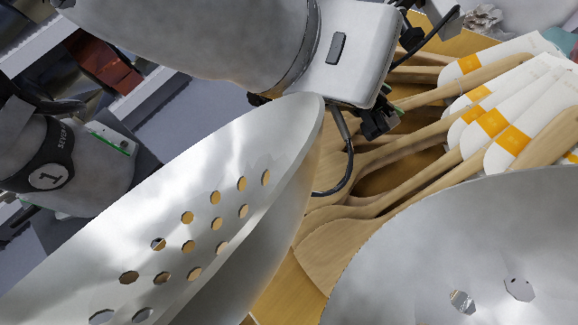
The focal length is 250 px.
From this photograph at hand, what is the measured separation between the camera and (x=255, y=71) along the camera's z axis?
6.67 inches

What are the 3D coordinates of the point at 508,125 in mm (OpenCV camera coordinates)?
(252, -43, 287)

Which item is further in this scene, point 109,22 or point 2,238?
point 2,238

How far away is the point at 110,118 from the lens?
1.763 ft

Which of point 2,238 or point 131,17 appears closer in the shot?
point 131,17

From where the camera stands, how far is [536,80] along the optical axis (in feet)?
0.922

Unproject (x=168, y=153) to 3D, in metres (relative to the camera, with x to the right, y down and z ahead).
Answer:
(-0.601, -0.047, 1.238)

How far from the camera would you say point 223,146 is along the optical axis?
81 millimetres

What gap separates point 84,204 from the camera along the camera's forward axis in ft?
1.355

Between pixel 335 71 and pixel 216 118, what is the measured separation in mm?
1179

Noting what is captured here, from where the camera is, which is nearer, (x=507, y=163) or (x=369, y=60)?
(x=369, y=60)

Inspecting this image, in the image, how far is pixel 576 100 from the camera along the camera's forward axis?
10.31 inches

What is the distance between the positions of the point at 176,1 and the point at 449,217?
0.451 ft

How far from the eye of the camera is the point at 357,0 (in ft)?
0.541

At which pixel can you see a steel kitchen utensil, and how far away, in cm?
(222, 289), 1.8 cm

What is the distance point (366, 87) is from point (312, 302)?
0.928 feet

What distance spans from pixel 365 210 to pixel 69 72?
141.9 centimetres

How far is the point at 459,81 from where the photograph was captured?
34.2 cm
